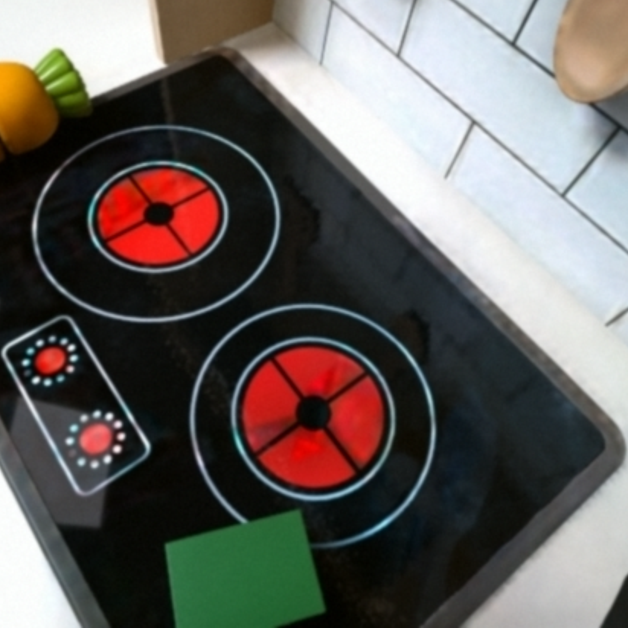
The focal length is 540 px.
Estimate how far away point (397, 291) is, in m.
0.233
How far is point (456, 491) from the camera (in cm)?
19.5
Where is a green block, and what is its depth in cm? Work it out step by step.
Location: (265, 569)
Edge pixels: (172, 597), (313, 561)
Size in the image = √((313 − 172)² + (597 − 561)²) = 146 px
Real size ≈ 3.8 cm
Depth = focal length × real size / size in the image = 540 × 3.8 / 146 = 14.1 cm
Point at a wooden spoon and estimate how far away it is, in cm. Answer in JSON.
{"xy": [621, 44], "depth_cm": 15.5}
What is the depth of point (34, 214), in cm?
24.1
